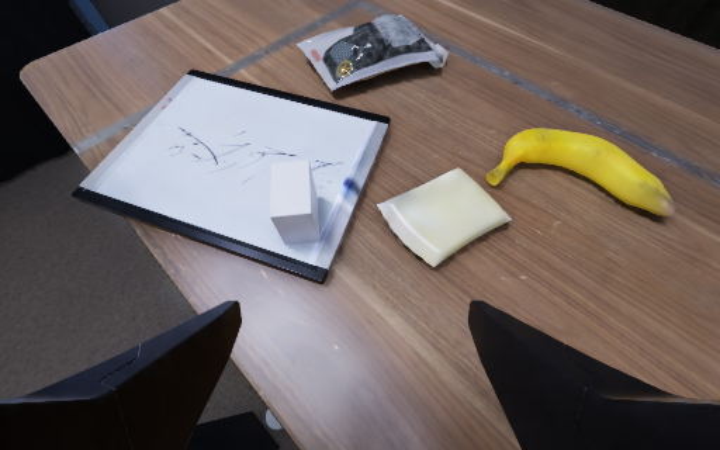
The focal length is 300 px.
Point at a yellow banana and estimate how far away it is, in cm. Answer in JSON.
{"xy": [627, 186], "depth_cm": 29.3}
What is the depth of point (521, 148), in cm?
31.0
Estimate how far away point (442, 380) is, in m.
0.233
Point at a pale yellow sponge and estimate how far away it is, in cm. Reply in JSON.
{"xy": [438, 211], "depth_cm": 28.3}
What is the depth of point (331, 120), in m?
0.351
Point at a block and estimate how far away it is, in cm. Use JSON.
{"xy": [298, 220], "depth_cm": 23.5}
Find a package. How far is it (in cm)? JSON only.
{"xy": [394, 38], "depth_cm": 36.9}
